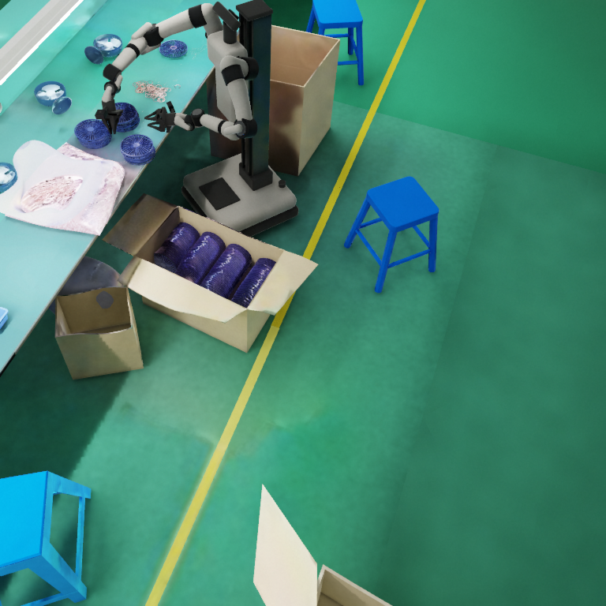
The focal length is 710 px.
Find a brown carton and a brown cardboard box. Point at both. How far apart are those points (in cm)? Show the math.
Brown carton: pixel (80, 342), depth ≈ 311.9 cm
Brown cardboard box: pixel (158, 293), depth ≈ 320.4 cm
Difference across the image ≈ 38.8 cm
Depth difference = 320.4 − 311.9 = 8.5 cm
Total distance = √(difference across the image² + depth difference²) = √(38.8² + 8.5²) = 39.7 cm
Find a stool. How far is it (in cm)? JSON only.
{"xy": [349, 17], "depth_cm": 441.3}
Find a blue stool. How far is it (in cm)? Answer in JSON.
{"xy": [35, 547], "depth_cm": 245.1}
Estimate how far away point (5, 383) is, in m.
3.310
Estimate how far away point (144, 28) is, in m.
3.117
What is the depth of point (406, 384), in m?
3.429
